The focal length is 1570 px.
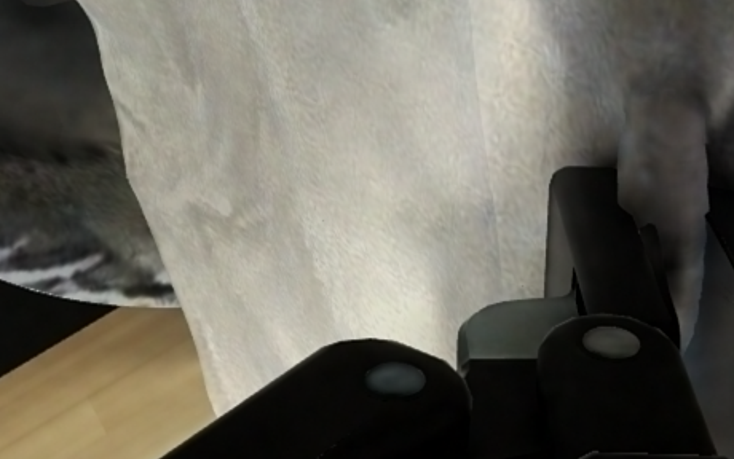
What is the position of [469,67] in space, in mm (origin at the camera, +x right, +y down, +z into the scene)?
(12, -19, 188)

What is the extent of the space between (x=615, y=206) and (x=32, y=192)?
0.869 feet

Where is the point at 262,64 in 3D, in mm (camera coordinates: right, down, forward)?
(-15, -24, 231)

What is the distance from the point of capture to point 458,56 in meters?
0.190

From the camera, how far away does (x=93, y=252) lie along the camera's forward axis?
405mm

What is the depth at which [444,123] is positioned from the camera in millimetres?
197

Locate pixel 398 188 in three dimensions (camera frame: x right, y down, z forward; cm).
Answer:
(0.4, -0.5, 21.0)

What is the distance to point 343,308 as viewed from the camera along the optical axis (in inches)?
9.46

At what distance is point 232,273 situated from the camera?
10.80 inches

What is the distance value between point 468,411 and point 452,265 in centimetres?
8.3

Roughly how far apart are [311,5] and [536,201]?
0.048 m

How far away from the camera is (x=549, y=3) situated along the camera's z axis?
174 mm

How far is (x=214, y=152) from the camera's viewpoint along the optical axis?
0.261 m

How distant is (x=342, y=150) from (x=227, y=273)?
2.50 inches

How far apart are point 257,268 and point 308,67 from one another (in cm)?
5.5

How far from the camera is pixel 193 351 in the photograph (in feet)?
5.684

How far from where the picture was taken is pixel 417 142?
204mm
